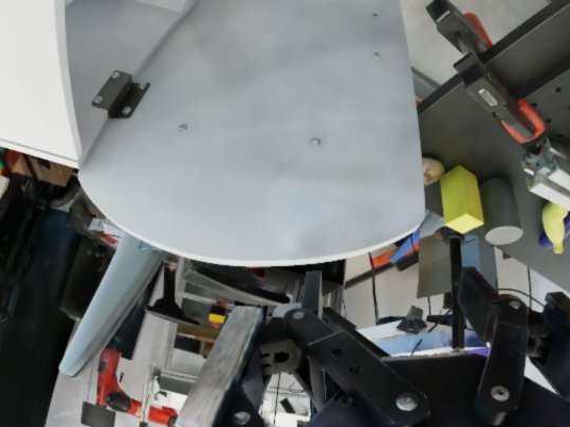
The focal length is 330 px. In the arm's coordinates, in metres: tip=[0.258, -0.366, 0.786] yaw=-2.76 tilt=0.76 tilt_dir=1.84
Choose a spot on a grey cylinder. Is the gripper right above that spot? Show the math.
Grey cylinder: at (507, 226)
Going straight down, the gripper lands: above the picture
Error right in the picture ≈ 0.139 m
Error up in the picture ≈ -0.107 m
Picture right, in the arm's axes = (cos(yaw), sin(yaw)) = (cos(-2.76), sin(-2.76)) = (-0.928, -0.372)
Picture up, in the arm's axes = (-sin(yaw), cos(yaw)) = (0.372, -0.928)
Move = error right × picture right + error up × picture up = 0.139 × (-0.928, -0.372) + (-0.107) × (0.372, -0.928) = (-0.169, 0.048) m
New position = tip + move = (0.258, -0.366) + (-0.169, 0.048) = (0.089, -0.318) m
Distance to move = √((-0.169)² + 0.048²) = 0.176 m
Lined up (within 0.02 m)? 0.176 ≥ 0.02, so no
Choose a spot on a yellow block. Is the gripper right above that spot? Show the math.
Yellow block: at (465, 219)
Going straight down, the gripper lands: above the picture
Error right in the picture ≈ 0.090 m
Error up in the picture ≈ -0.107 m
Picture right, in the arm's axes = (cos(yaw), sin(yaw)) = (cos(-2.76), sin(-2.76)) = (-0.928, -0.372)
Picture up, in the arm's axes = (-sin(yaw), cos(yaw)) = (0.372, -0.928)
Move = error right × picture right + error up × picture up = 0.090 × (-0.928, -0.372) + (-0.107) × (0.372, -0.928) = (-0.123, 0.066) m
New position = tip + move = (0.258, -0.366) + (-0.123, 0.066) = (0.135, -0.300) m
Distance to move = √((-0.123)² + 0.066²) = 0.140 m
Lined up (within 0.02 m)? 0.140 ≥ 0.02, so no
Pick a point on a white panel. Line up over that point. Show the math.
White panel: at (319, 175)
Going straight down, the gripper lands: above the picture
Error right in the picture ≈ -0.046 m
Error up in the picture ≈ -0.010 m
Picture right, in the arm's axes = (cos(yaw), sin(yaw)) = (cos(-2.76), sin(-2.76)) = (-0.928, -0.372)
Picture up, in the arm's axes = (-sin(yaw), cos(yaw)) = (0.372, -0.928)
Move = error right × picture right + error up × picture up = -0.046 × (-0.928, -0.372) + (-0.010) × (0.372, -0.928) = (0.039, 0.026) m
New position = tip + move = (0.258, -0.366) + (0.039, 0.026) = (0.297, -0.340) m
Distance to move = √(0.039² + 0.026²) = 0.047 m
Lined up to begin with (within 0.02 m)? 0.047 ≥ 0.02, so no
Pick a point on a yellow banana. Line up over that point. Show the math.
Yellow banana: at (555, 226)
Going straight down, the gripper lands: above the picture
Error right in the picture ≈ 0.238 m
Error up in the picture ≈ -0.148 m
Picture right, in the arm's axes = (cos(yaw), sin(yaw)) = (cos(-2.76), sin(-2.76)) = (-0.928, -0.372)
Picture up, in the arm's axes = (-sin(yaw), cos(yaw)) = (0.372, -0.928)
Move = error right × picture right + error up × picture up = 0.238 × (-0.928, -0.372) + (-0.148) × (0.372, -0.928) = (-0.276, 0.049) m
New position = tip + move = (0.258, -0.366) + (-0.276, 0.049) = (-0.018, -0.317) m
Distance to move = √((-0.276)² + 0.049²) = 0.280 m
Lined up to begin with (within 0.02 m)? 0.280 ≥ 0.02, so no
